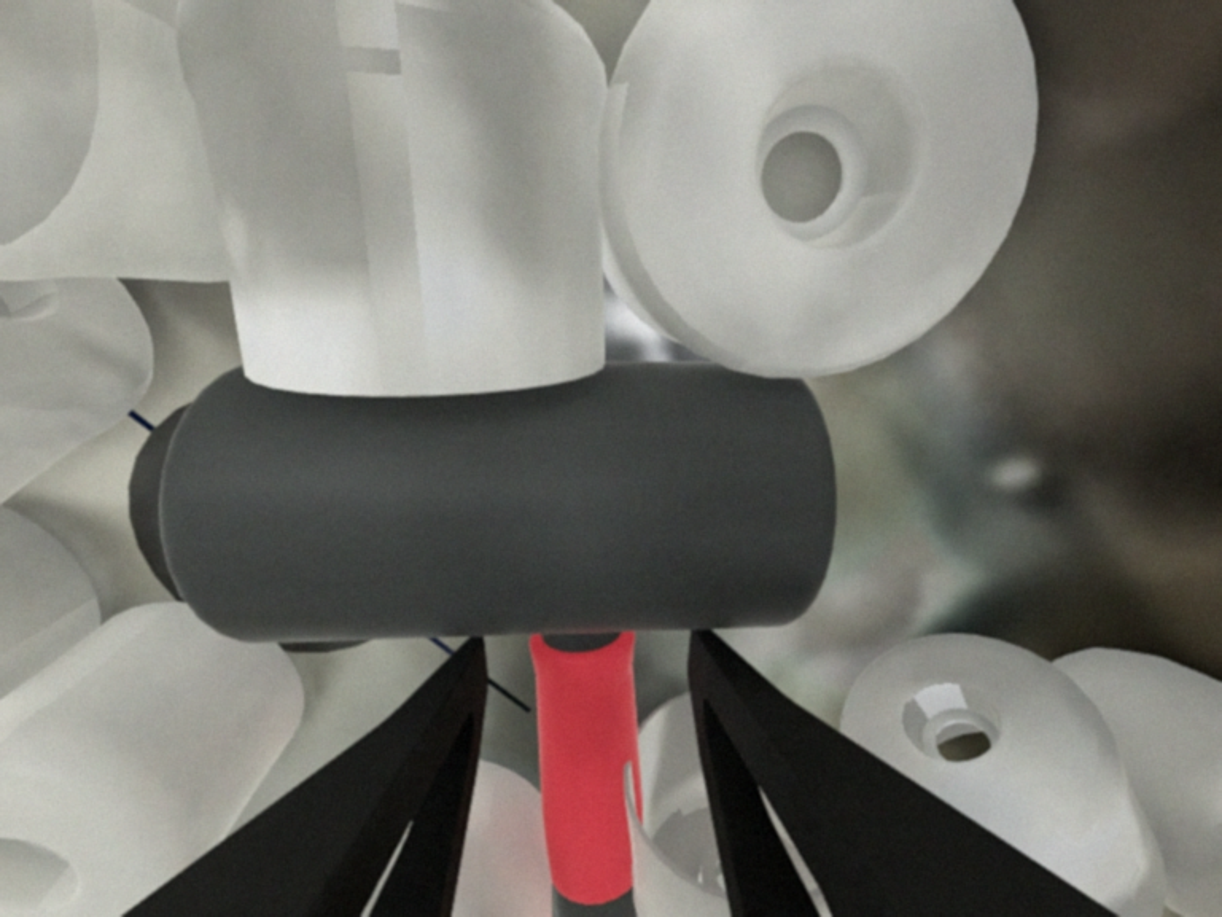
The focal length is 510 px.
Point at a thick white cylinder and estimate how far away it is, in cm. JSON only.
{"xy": [847, 67], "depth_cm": 6.2}
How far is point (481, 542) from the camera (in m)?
0.076
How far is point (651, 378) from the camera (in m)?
0.087
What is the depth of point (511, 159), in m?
0.061
